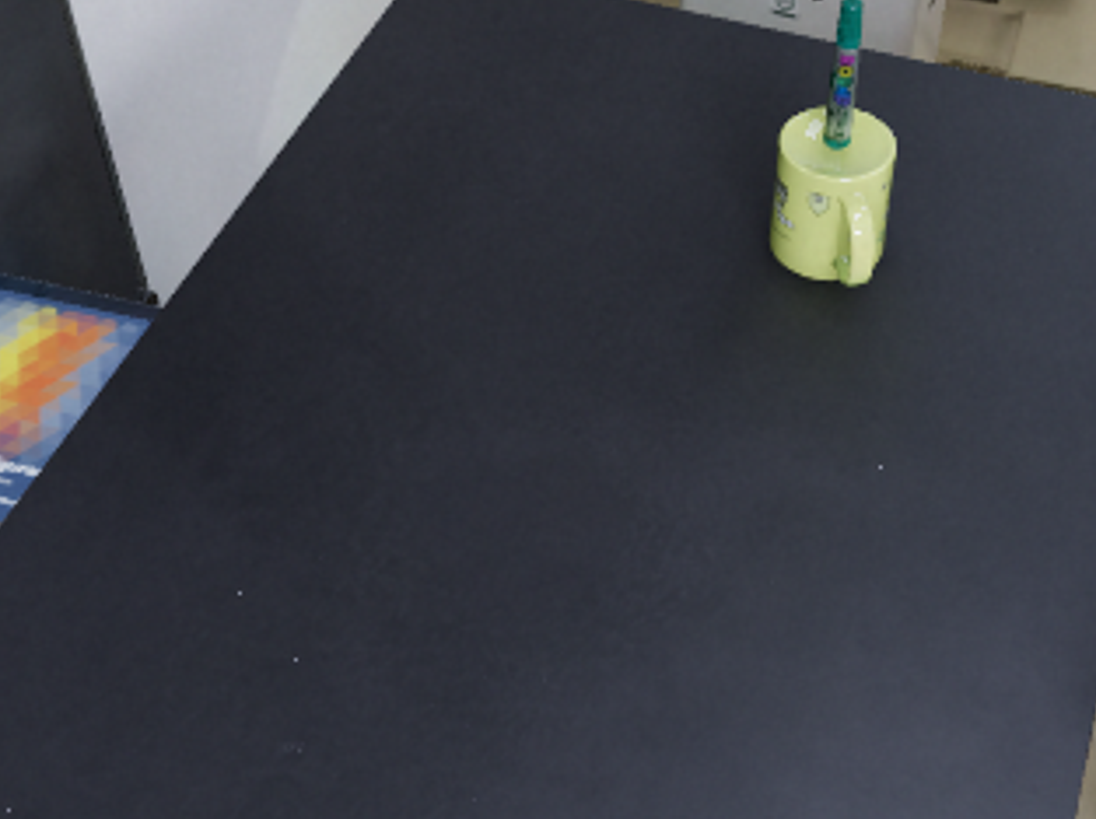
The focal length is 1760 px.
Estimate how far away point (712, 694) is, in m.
1.062
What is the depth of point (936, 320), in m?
1.284
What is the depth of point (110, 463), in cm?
116.0
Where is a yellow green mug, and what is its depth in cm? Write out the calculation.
Location: (814, 187)
Opposite edges: (774, 187), (888, 202)
Size in the image = sqrt((888 - 774)^2 + (202 - 187)^2) = 115 px
Physical size: about 8.3 cm
Depth = focal length * physical size / size in the image = 1760 * 8.3 / 115 = 127.0 cm
